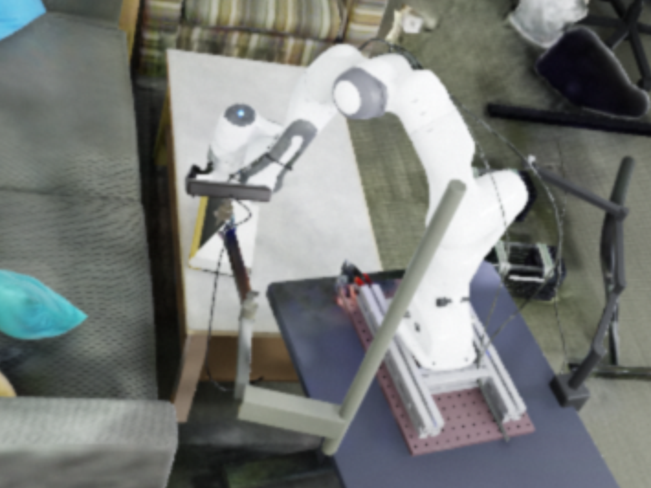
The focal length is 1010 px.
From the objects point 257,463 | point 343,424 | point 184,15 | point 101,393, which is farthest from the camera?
point 184,15

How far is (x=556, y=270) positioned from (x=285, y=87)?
1110 mm

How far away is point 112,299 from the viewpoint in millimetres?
2521

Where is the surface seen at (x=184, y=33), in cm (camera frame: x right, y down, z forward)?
(-49.5, -73.9, 362.2)

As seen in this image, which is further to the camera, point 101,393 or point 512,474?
point 101,393

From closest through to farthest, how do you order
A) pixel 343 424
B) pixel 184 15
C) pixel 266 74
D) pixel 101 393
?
pixel 343 424, pixel 101 393, pixel 266 74, pixel 184 15

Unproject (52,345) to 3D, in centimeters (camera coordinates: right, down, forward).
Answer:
(-63.2, 23.6, 238.0)

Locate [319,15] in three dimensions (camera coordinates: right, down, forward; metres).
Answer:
(-0.018, -0.817, 3.655)

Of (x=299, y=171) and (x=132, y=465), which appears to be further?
(x=299, y=171)

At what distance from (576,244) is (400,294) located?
231.4 centimetres

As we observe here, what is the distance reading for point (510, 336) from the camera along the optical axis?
7.725ft

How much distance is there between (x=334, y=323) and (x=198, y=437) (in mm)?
773

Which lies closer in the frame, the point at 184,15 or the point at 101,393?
the point at 101,393

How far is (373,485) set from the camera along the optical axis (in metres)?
1.98

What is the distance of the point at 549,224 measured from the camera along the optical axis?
3.86 meters

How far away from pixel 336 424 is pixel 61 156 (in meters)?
1.36

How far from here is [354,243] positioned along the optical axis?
2863 millimetres

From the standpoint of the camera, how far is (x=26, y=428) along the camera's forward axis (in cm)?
199.7

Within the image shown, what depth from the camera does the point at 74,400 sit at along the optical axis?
6.784ft

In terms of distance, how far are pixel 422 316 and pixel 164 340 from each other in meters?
1.12

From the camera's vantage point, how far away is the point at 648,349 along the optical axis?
3.53 meters

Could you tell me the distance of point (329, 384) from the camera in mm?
2126

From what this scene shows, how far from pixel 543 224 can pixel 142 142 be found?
1525 mm
